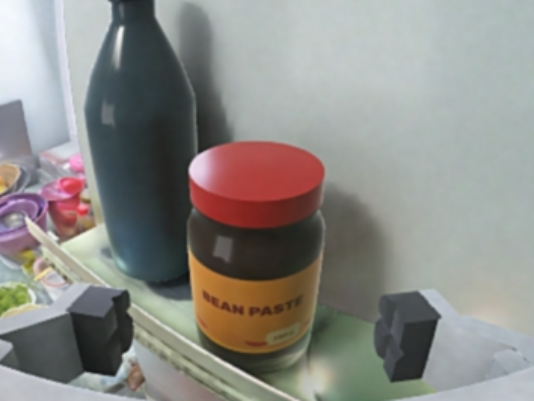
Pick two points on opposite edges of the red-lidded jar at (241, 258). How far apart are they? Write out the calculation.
Actual span: about 5.9 cm
Endpoints: (188, 258), (322, 258)
Span in the image = 322 - 188 = 134 px
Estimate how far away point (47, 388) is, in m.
0.035
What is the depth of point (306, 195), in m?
0.133
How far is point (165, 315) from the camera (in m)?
0.211
